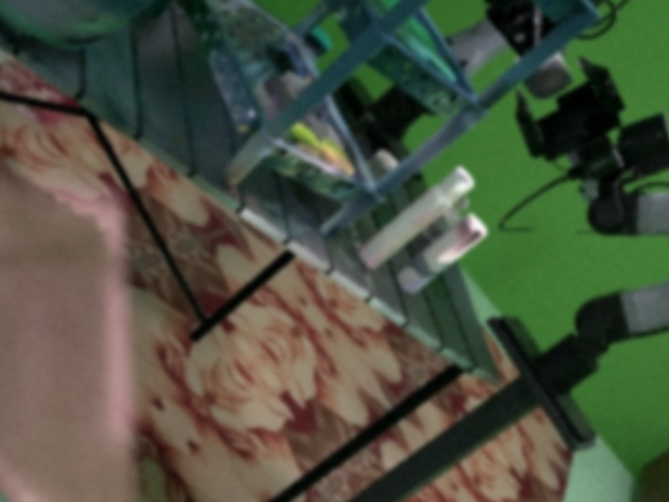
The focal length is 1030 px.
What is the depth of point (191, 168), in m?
0.98
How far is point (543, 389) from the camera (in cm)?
136.2
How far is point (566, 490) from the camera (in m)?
2.84
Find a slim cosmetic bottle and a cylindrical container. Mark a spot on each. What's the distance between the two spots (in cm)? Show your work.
Slim cosmetic bottle: pixel (366, 252), depth: about 117.3 cm
Cylindrical container: pixel (472, 229), depth: about 118.5 cm
Difference in the image plane: about 12.5 cm
Depth difference = 118.5 - 117.3 = 1.2 cm
Straight-line distance = sqrt(difference in the image plane^2 + depth difference^2) = sqrt(12.5^2 + 1.2^2) = 12.6 cm
